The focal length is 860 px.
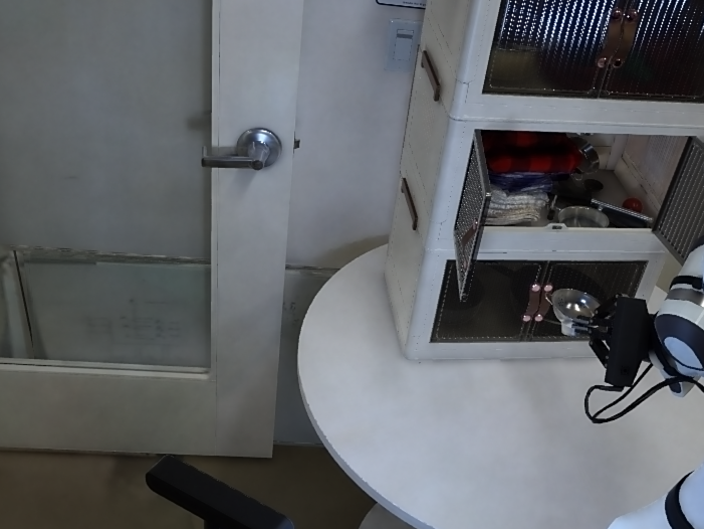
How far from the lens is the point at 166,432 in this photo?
2.291 metres

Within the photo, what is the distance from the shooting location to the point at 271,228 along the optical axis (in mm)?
1898

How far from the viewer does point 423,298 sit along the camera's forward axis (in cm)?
159.8

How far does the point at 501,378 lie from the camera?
5.513 feet

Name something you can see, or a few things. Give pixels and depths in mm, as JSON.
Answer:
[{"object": "folded cloth", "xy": [501, 204], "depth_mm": 1568}, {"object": "blue cloth", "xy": [515, 180], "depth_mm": 1556}]

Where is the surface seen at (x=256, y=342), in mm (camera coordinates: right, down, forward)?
(-233, 190, 2103)

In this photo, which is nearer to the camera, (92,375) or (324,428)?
(324,428)

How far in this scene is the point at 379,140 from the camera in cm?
192.9

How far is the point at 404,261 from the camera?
170.0 centimetres

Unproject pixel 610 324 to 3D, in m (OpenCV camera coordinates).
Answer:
(0.412, 0.095, 1.367)

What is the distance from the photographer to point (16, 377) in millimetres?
2151

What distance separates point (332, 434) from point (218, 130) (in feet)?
2.162

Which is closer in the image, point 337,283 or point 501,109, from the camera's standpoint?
point 501,109

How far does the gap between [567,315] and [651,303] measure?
1.861 ft

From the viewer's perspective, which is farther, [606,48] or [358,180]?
[358,180]

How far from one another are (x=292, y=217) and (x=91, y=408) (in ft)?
2.415

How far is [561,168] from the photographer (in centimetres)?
156.1

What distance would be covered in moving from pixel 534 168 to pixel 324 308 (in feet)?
1.741
